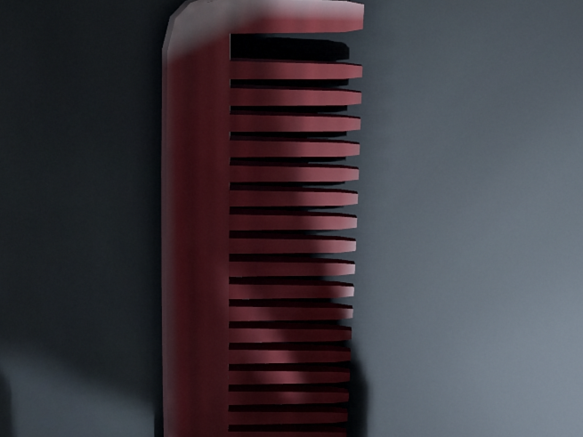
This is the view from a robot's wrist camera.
Operator: depth of the spot at (90,356)
Robot: That's 4.5 inches.
Operator: Let me know the depth of the red comb @ (213,295).
Robot: About 4.2 inches from the camera.
Operator: What's the distance to the spot at (554,263) from the camera position?
Robot: About 4.4 inches.
Operator: Would the spot at (279,205) be more than 10 inches from the camera in this shot?
Robot: No.
Operator: What's the z-distance of the spot at (420,242) from the camera?
Robot: The depth is 4.4 inches.
Operator: What depth would a depth sensor at the camera report for the spot at (352,125)?
Robot: Roughly 4.0 inches.
